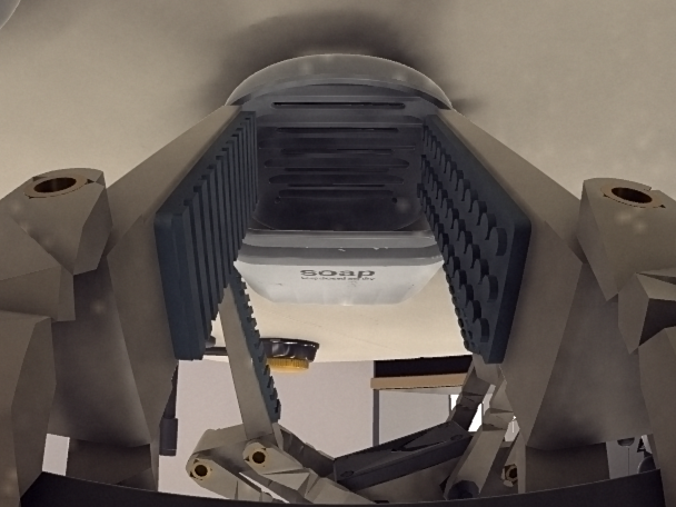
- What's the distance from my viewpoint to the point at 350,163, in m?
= 0.146
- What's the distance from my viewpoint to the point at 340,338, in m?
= 0.544
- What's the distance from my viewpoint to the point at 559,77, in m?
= 0.114
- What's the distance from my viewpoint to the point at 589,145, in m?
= 0.146
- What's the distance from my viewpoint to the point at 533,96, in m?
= 0.123
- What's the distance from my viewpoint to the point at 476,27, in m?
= 0.100
